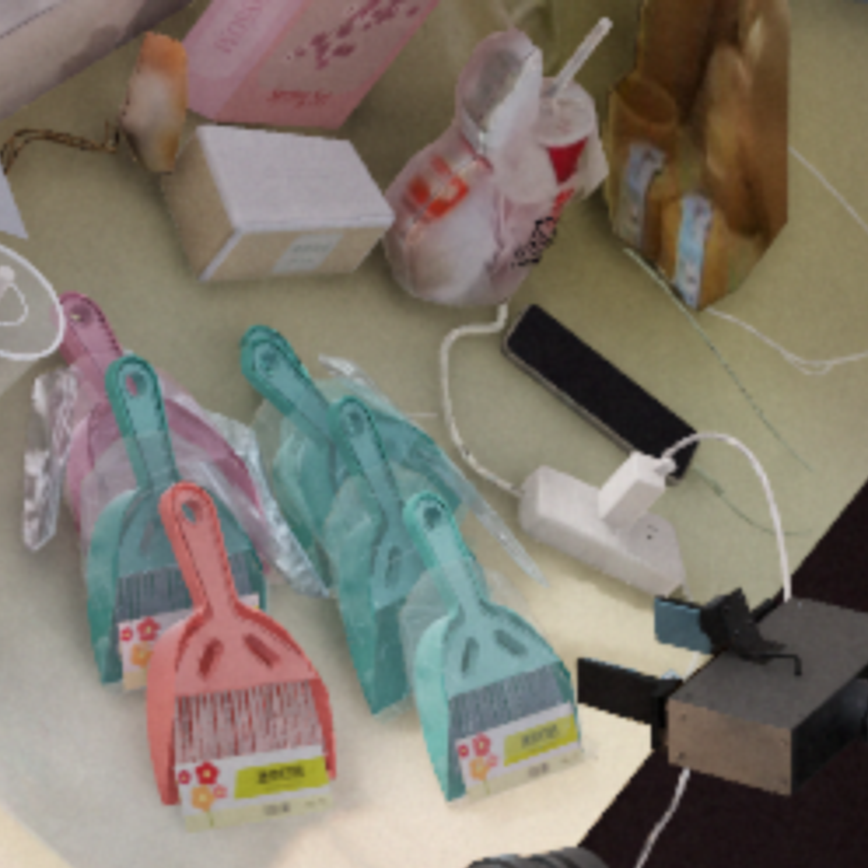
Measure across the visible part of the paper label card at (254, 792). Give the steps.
Actual size ~ 3.9 cm
Edges: (248, 756), (259, 822)
Size in the image = sqrt((259 - 248)**2 + (822 - 756)**2) = 67 px
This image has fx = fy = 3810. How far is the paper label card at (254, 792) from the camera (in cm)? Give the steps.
Depth = focal length * actual size / size in the image = 3810 * 3.9 / 67 = 221.8 cm
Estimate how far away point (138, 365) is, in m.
2.30
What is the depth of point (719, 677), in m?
2.25
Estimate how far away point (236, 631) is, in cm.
227.5
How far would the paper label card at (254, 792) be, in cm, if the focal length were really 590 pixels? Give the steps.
Depth = focal length * actual size / size in the image = 590 * 3.9 / 67 = 34.3 cm
